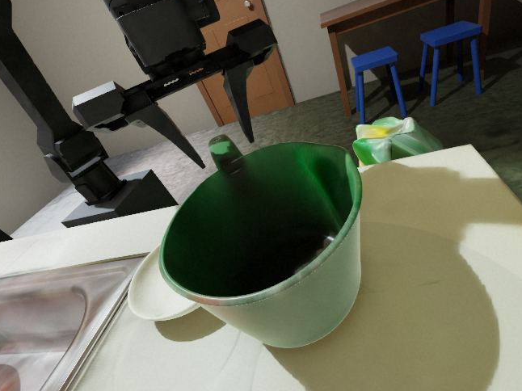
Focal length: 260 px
(1) Edge to edge, how wide is the green plastic dipper seen at (268, 233)?
Solution: About 0.141 m across.
(2) Find the depth of the green plastic dipper seen at (268, 233).
Solution: Close to 0.285 m.
